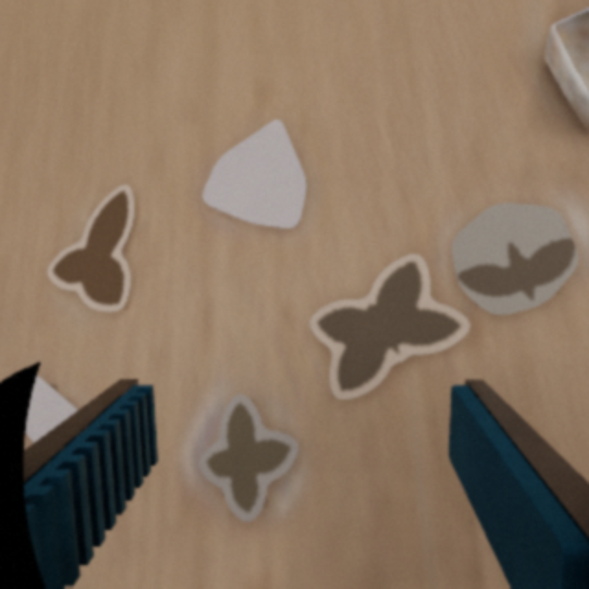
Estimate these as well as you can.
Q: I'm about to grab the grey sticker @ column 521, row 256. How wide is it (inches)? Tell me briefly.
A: Something like 2.1in.
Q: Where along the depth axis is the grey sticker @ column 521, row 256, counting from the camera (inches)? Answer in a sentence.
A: It's roughly 8.9in from the lens.
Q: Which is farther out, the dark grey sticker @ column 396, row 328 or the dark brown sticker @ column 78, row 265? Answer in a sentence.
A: The dark brown sticker is farther.
